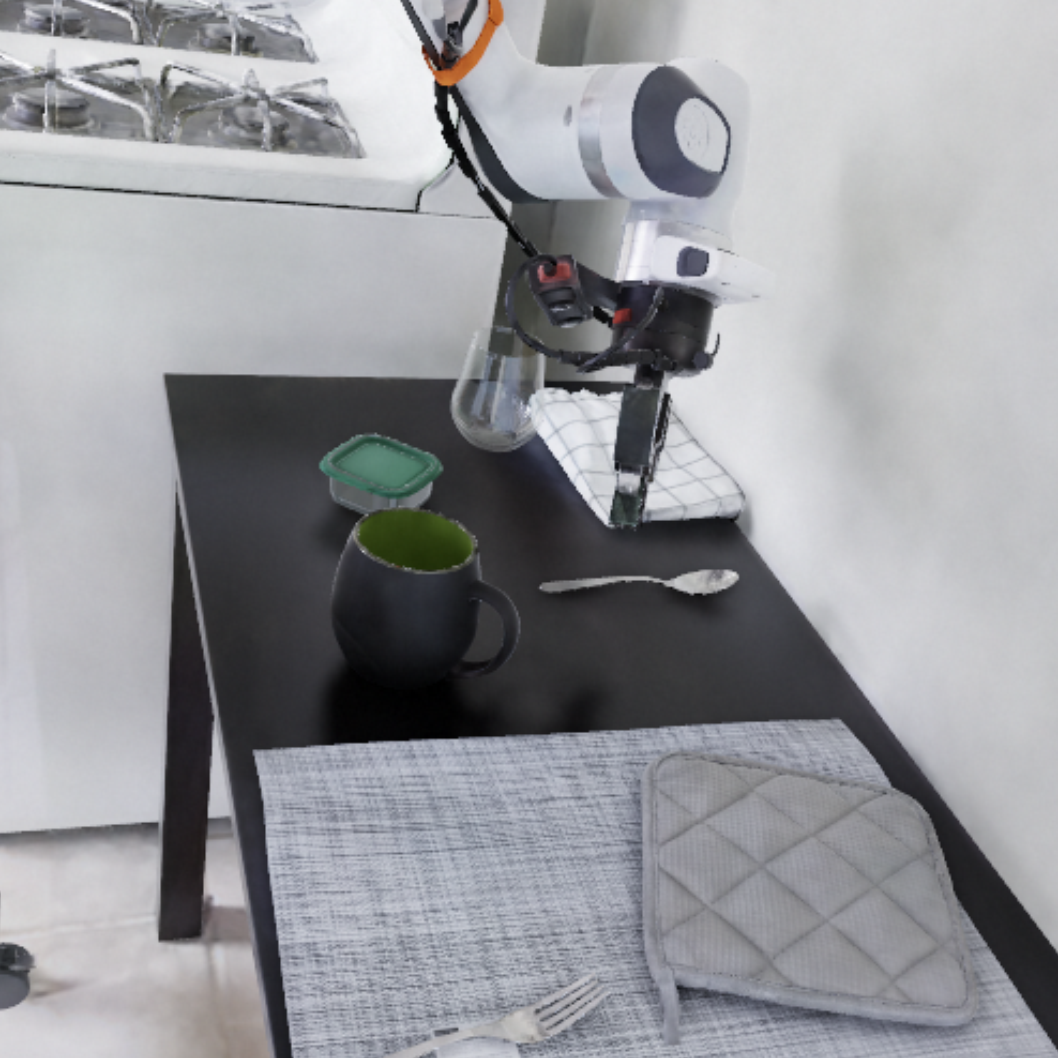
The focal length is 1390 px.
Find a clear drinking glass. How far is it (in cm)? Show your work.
Position in the image: (515, 405)
Endpoints: (496, 325), (496, 451)
Span in pixels = 451 - 325 = 126 px
Actual span ≈ 12.2 cm
Distance = focal length * actual span / span in pixels = 1390 * 12.2 / 126 = 134.6 cm
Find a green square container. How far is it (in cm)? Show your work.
Position in the image: (375, 465)
Endpoints: (327, 456), (428, 496)
Span in pixels = sqrt((428 - 327)^2 + (496 - 456)^2) = 109 px
Actual span ≈ 9.6 cm
Distance = focal length * actual span / span in pixels = 1390 * 9.6 / 109 = 122.4 cm
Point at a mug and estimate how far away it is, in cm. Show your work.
Position in the image: (418, 641)
Endpoints: (404, 507), (436, 682)
Span in pixels = sqrt((436 - 404)^2 + (682 - 507)^2) = 178 px
Actual span ≈ 12.9 cm
Distance = focal length * actual span / span in pixels = 1390 * 12.9 / 178 = 100.7 cm
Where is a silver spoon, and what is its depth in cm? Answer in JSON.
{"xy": [701, 579], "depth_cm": 119.8}
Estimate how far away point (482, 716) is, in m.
0.998
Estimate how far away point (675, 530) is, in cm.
127.3
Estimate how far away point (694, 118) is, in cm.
97.5
